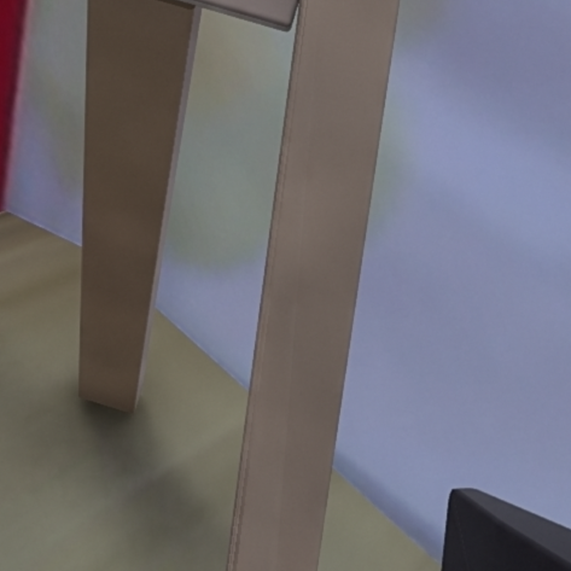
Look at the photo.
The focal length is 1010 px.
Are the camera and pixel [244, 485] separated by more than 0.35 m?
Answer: No
